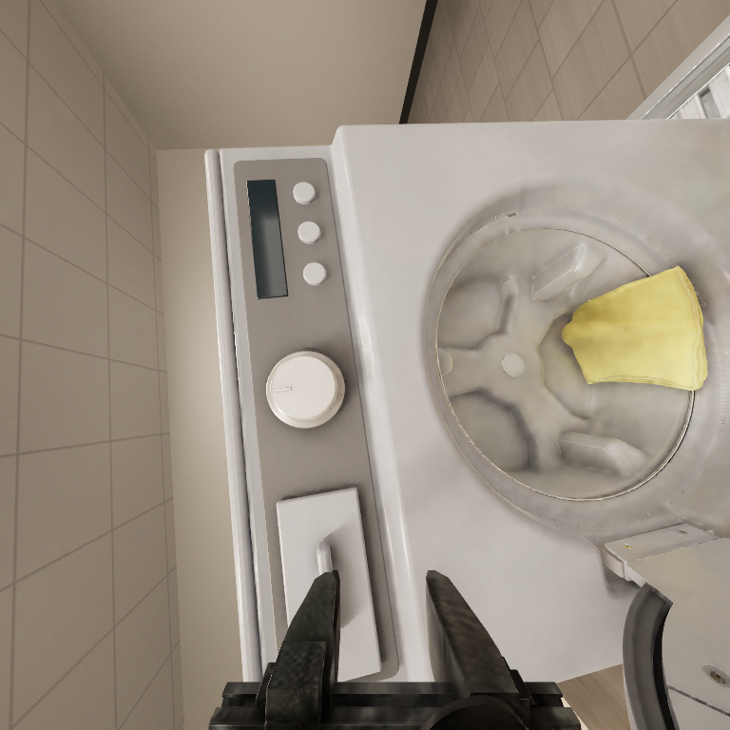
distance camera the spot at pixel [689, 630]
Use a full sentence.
The camera is separated from the spot at pixel [689, 630] by 13.2 centimetres.
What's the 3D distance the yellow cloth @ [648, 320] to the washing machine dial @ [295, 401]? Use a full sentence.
The vector from the yellow cloth @ [648, 320] to the washing machine dial @ [295, 401] has a length of 31.9 centimetres.
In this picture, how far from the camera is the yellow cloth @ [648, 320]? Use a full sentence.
The distance between the camera and the yellow cloth @ [648, 320] comes out to 25.7 centimetres.
